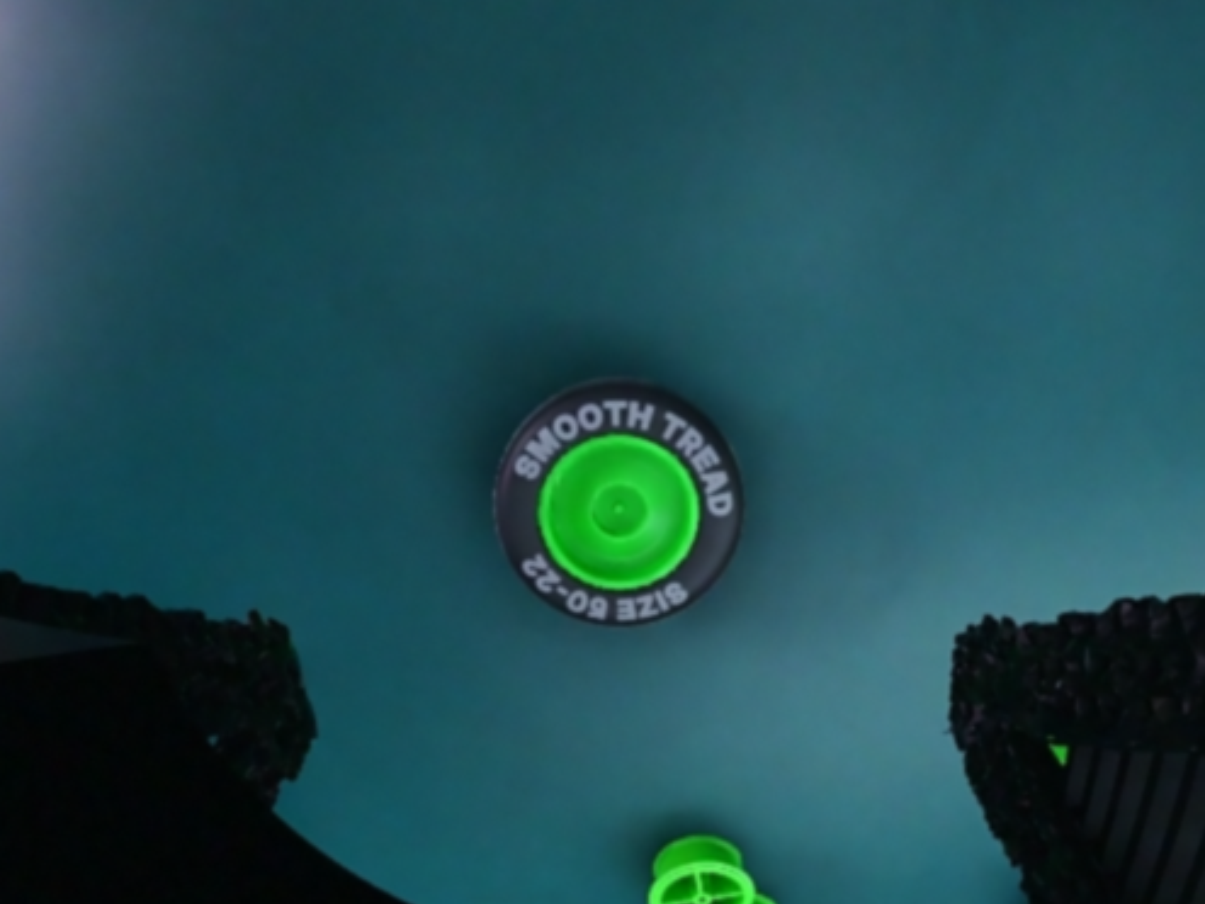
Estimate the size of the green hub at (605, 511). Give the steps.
Actual span ≈ 3.1 cm
Endpoints: (536, 511), (699, 511)
Span in the image = 699 - 536 = 163 px
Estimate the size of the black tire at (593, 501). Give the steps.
Actual span ≈ 4.9 cm
Endpoints: (493, 501), (745, 501)
Span in the image = 745 - 493 = 252 px
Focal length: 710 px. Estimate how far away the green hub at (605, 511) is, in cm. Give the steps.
Distance from the camera = focal length · actual span / span in the image = 710 · 3.1 / 163 = 13.5 cm
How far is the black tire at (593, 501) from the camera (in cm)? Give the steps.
Distance from the camera = focal length · actual span / span in the image = 710 · 4.9 / 252 = 13.8 cm
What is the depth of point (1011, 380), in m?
0.15
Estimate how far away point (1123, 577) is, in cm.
16.6
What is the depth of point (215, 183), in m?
0.14
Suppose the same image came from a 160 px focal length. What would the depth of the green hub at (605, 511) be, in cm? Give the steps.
Distance from the camera = focal length · actual span / span in the image = 160 · 3.1 / 163 = 3.0 cm
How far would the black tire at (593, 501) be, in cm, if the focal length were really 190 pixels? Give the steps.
Distance from the camera = focal length · actual span / span in the image = 190 · 4.9 / 252 = 3.7 cm
